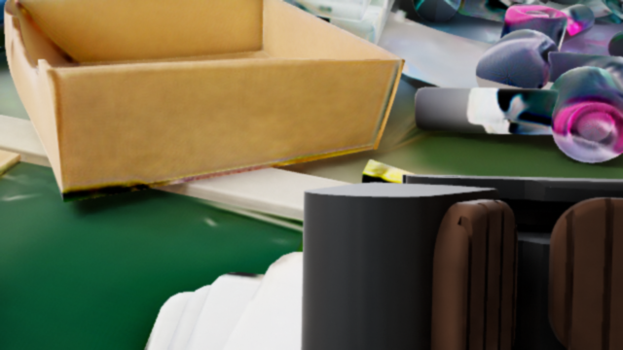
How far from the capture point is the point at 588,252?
63 mm

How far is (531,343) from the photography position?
0.068 metres

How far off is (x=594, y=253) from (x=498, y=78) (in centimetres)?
48.0

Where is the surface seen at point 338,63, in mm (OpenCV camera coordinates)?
(17, -71, 387)

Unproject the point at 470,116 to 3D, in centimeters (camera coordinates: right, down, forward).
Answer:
(12.0, -4.5, 45.9)

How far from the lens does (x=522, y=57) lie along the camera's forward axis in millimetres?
500

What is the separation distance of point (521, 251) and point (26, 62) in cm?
38.8

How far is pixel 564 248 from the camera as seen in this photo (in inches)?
2.51

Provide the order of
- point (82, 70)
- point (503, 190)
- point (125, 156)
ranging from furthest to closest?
point (125, 156) → point (82, 70) → point (503, 190)

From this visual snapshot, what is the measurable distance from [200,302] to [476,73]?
0.346 metres

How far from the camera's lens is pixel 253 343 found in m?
0.178

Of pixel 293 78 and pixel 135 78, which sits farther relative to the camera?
pixel 293 78

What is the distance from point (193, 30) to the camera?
1.862ft

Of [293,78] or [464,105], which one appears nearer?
[293,78]

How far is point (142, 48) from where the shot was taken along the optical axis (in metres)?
0.553

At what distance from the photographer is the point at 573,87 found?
44.0 cm

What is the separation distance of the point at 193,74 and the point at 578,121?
277mm
